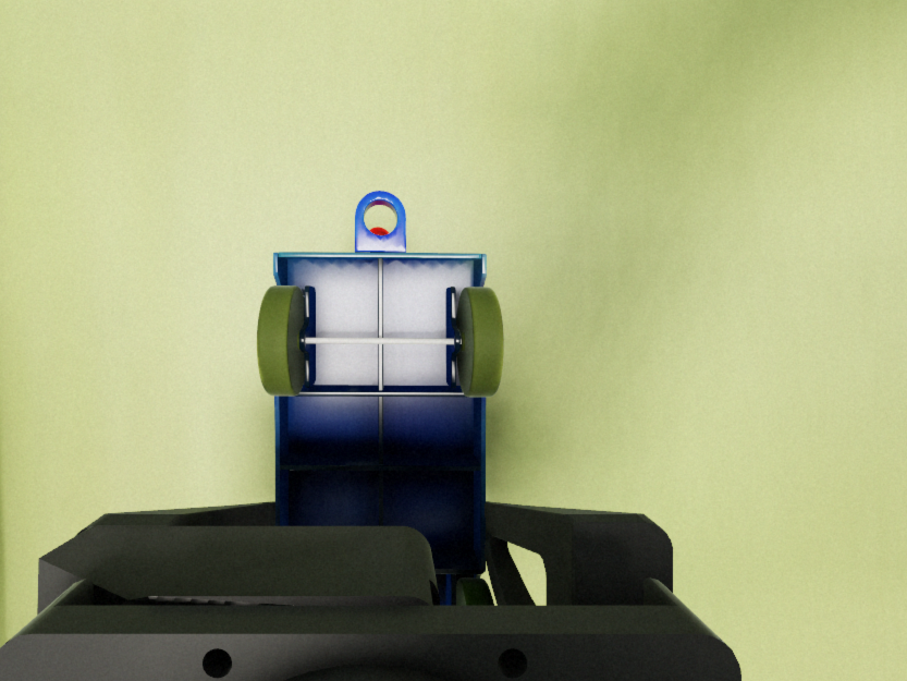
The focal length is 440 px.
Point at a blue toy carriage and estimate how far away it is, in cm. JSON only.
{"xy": [353, 330], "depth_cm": 16.5}
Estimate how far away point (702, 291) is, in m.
0.245
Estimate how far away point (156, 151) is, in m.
0.243
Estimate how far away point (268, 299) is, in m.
0.134
